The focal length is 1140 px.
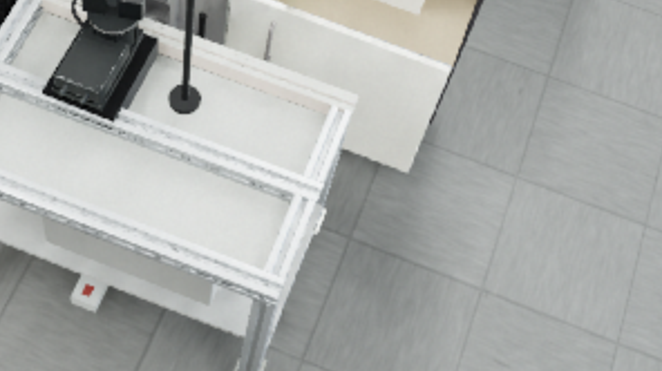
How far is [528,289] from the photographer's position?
8.317ft

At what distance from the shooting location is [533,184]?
2663 millimetres

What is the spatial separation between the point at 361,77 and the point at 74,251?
678mm

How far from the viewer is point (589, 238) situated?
2617 mm

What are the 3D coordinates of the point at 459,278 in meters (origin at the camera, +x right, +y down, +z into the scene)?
(0.278, 0.201, 2.523)

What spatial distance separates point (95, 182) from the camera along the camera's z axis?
1977 millimetres

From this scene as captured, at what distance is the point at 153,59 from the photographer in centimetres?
209.4

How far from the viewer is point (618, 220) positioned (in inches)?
104.33

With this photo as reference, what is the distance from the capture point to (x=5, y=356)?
2.292 m

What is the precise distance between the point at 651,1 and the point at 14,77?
171.1 centimetres

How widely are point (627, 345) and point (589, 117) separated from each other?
1.871ft

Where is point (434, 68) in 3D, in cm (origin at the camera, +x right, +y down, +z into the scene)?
(20.2, -23.0, 223.8)

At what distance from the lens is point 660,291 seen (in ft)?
8.462

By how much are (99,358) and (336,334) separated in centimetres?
49.6

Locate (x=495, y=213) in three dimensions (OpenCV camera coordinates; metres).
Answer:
(0.369, 0.062, 2.612)

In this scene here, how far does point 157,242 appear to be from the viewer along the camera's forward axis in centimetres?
191.0
